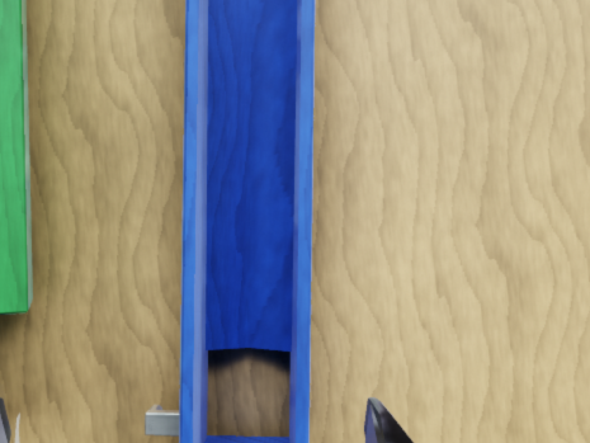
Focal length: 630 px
Question: depth from camera for the spot at pixel [103, 112]
Report lengths in centimetres. Leave out the unit.
Answer: 16.6

Question: depth from camera for the spot at pixel [18, 57]
Report lengths in centimetres. Leave out the unit.
Answer: 13.9

Question: Estimate the camera's range to the blue chute seen at [245, 74]. Report lengths in centimetres. Leave out the unit.
Answer: 15.9

